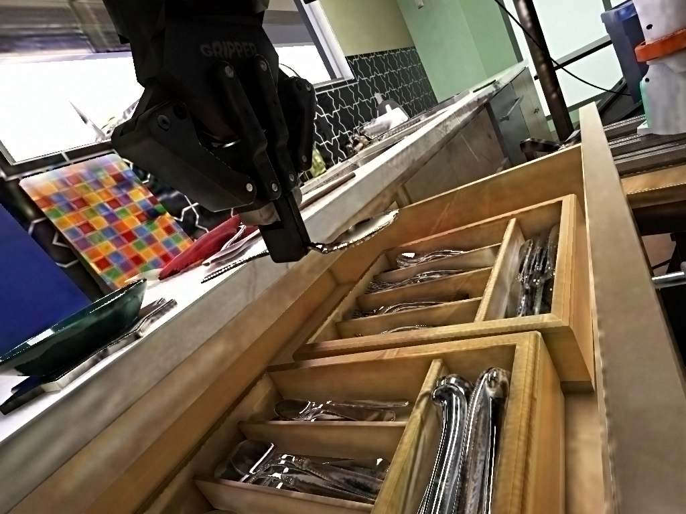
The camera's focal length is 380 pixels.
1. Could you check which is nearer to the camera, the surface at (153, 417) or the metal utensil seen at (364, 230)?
the metal utensil seen at (364, 230)
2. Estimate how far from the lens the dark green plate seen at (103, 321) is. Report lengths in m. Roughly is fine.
0.29 metres
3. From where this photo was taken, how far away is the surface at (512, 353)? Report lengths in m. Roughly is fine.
0.30 metres
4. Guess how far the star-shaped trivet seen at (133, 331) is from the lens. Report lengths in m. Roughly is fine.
0.29 metres
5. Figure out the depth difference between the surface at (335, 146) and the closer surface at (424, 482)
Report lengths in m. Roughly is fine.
1.45 metres
